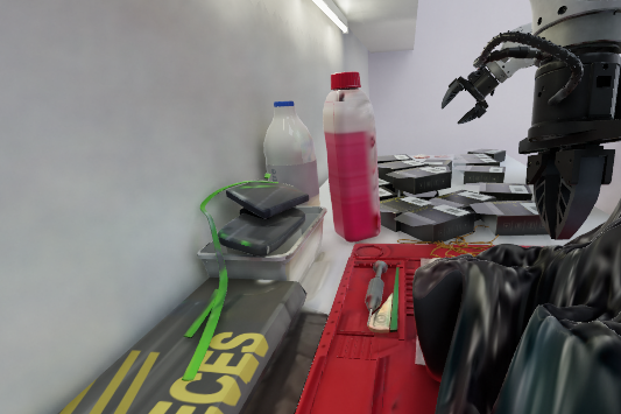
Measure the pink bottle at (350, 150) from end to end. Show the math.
Actual span ≈ 21.5 cm
Edges: (345, 88), (359, 241)
Span in the image = √((359 - 345)² + (241 - 88)²) = 154 px
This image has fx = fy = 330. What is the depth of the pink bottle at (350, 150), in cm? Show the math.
Distance = focal length · actual span / span in the image = 330 · 21.5 / 154 = 46.1 cm
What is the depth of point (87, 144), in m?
0.229
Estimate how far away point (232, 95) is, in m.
0.420
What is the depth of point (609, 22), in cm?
27.2
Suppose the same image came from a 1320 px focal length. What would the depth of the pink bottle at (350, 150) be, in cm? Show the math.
Distance = focal length · actual span / span in the image = 1320 · 21.5 / 154 = 184.3 cm
